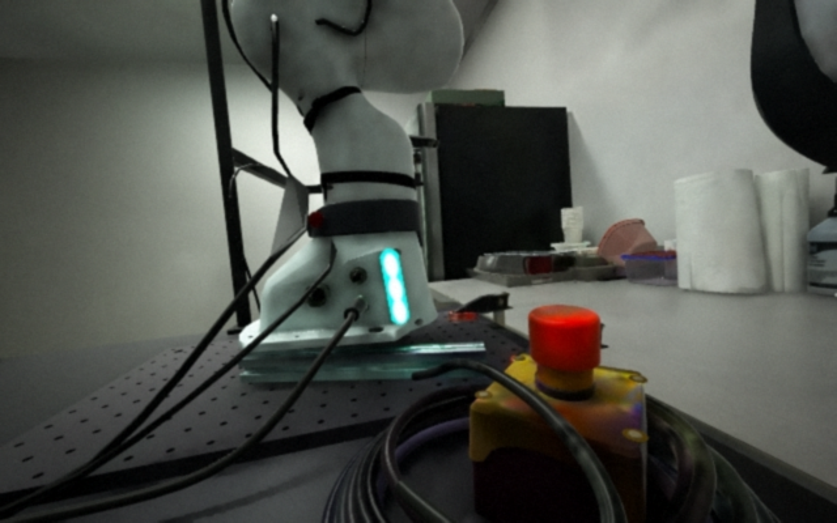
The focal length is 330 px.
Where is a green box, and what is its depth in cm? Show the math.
Pixel: (461, 97)
Opposite edges: (427, 95), (504, 97)
Apparent size = √((504 - 427)² + (97 - 95)²) = 77 px
Physical size ≈ 40.1 cm
Depth = focal length × physical size / apparent size = 330 × 40.1 / 77 = 171.9 cm
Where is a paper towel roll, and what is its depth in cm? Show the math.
Pixel: (790, 203)
Opposite edges: (782, 171), (782, 292)
Apparent size = 292 - 171 = 121 px
Physical size ≈ 27.6 cm
Depth = focal length × physical size / apparent size = 330 × 27.6 / 121 = 75.3 cm
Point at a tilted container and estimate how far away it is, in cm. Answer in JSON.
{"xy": [634, 239], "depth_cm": 104.5}
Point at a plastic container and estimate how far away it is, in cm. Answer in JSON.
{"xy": [645, 268], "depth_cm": 95.9}
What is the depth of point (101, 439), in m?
0.25
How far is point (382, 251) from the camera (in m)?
0.33
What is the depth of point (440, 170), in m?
1.46
